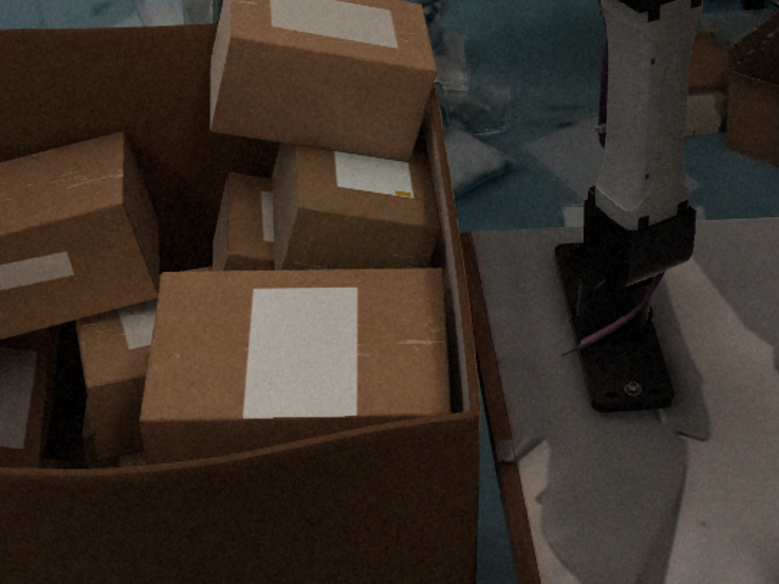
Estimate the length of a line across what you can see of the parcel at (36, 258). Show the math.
Actual span ≈ 18.7 cm
Edge pixels: (11, 159), (54, 326)
Span in pixels = √((54 - 11)² + (326 - 159)²) = 172 px
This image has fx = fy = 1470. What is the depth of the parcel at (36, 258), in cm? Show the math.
Distance from the camera = focal length · actual span / span in pixels = 1470 · 18.7 / 172 = 159.8 cm
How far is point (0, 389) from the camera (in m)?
1.623
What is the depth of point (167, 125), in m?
1.575
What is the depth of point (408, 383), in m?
1.256
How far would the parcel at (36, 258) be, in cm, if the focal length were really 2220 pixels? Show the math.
Distance from the camera = focal length · actual span / span in pixels = 2220 · 18.7 / 172 = 241.4 cm
